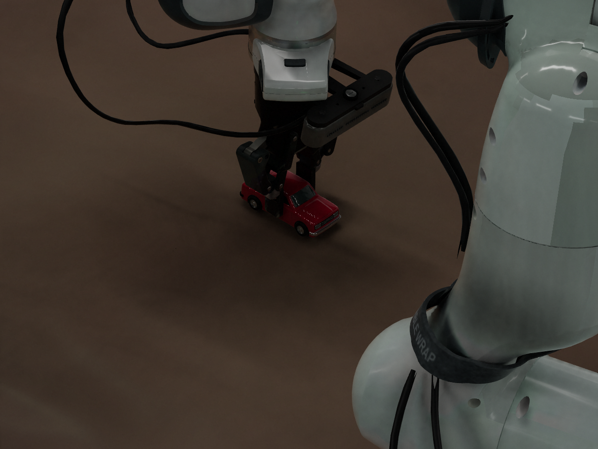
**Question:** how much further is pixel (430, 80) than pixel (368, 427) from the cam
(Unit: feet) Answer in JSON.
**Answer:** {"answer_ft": 3.0}

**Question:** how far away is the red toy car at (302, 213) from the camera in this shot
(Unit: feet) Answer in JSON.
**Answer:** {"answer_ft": 7.1}

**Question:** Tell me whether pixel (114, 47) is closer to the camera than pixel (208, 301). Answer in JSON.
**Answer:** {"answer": false}

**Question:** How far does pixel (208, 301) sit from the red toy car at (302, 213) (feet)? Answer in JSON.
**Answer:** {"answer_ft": 0.5}

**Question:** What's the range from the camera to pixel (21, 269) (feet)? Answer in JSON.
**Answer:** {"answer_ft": 7.0}

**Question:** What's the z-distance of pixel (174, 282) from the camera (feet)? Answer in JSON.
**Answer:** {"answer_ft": 7.0}

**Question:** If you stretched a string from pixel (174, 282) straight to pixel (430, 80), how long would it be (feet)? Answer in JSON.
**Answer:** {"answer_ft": 1.5}

